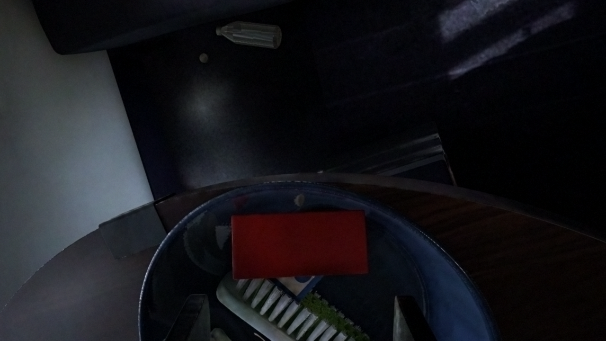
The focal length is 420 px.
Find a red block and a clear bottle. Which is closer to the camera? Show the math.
Red block: pixel (262, 250), depth: about 19.0 cm
Clear bottle: pixel (262, 31), depth: about 125.3 cm
Depths: 19.0 < 125.3
Closer to the camera: red block
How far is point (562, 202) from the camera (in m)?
1.204
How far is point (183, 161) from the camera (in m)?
1.491
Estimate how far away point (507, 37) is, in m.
1.149
